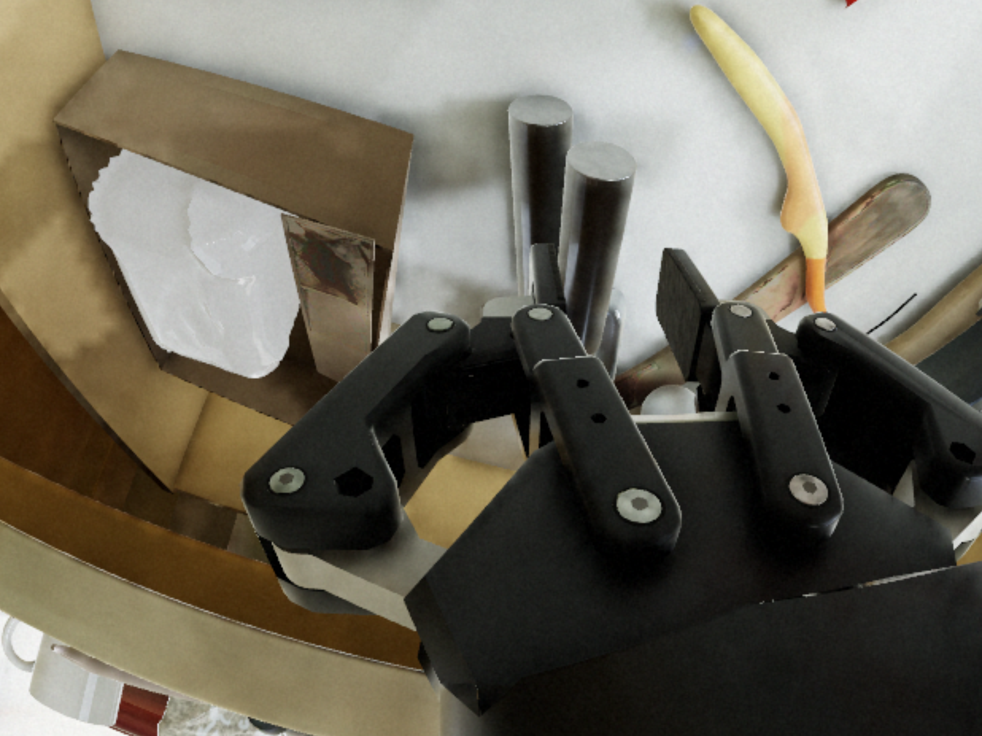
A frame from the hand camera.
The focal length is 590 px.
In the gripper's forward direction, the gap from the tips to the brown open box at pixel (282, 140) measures 4.8 centimeters.
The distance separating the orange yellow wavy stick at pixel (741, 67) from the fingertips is 7.7 centimeters.
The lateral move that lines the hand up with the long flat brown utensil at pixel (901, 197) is 12.1 centimeters right.
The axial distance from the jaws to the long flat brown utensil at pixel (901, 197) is 3.2 centimeters.
